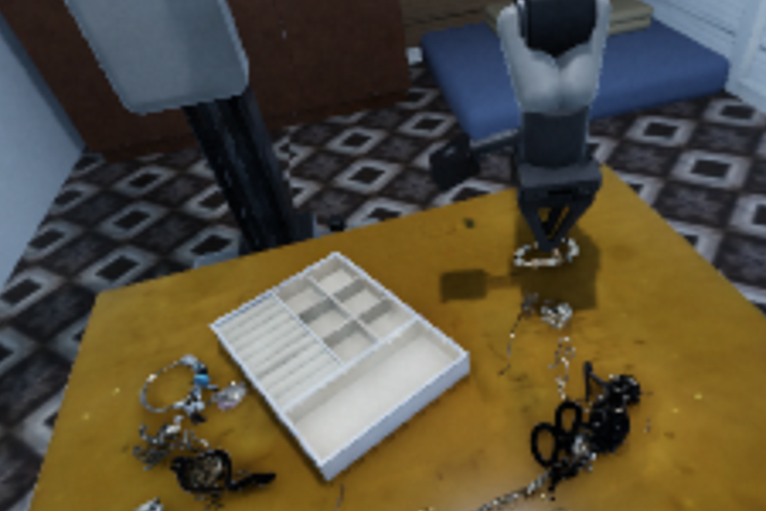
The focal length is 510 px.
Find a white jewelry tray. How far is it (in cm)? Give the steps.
Location: (352, 393)
Edges: (269, 403), (401, 301)
Apparent size = √((401 - 269)² + (403 - 301)²) = 167 px
Real size ≈ 15.7 cm
Depth = focal length × real size / apparent size = 510 × 15.7 / 167 = 47.9 cm
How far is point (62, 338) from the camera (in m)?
1.33
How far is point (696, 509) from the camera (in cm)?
35.4
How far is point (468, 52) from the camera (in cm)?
203.7
